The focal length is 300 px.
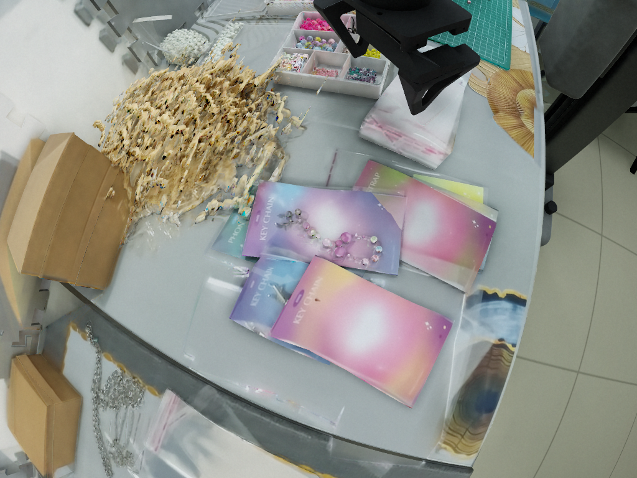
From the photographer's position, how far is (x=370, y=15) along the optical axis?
0.15 metres

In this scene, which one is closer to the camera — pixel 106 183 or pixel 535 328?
pixel 106 183

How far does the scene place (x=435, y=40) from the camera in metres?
0.33

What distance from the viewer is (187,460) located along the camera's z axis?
0.25m

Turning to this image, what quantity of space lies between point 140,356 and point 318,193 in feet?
0.91

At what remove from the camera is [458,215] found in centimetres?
27.2

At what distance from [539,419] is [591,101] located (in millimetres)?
1095

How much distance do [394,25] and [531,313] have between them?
3.683ft

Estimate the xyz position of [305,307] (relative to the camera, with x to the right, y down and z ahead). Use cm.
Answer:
(-1.2, 6.1, 26.2)

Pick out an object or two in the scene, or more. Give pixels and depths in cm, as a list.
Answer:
- pink keychain packet (318, 309): 26.2 cm
- mailing box (51, 432): 21.9 cm
- brown cardboard box (73, 178): 22.4 cm
- purple keychain packet (339, 223): 28.7 cm

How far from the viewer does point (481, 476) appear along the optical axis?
0.76 m

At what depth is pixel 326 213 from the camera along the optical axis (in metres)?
0.29

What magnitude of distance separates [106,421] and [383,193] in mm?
446

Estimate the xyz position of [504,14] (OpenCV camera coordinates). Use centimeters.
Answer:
(32.3, -39.0, 33.9)

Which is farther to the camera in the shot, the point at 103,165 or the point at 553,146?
the point at 553,146

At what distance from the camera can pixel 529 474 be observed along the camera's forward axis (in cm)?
71.4

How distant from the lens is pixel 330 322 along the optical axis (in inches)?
10.27

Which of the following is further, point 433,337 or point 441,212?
point 441,212
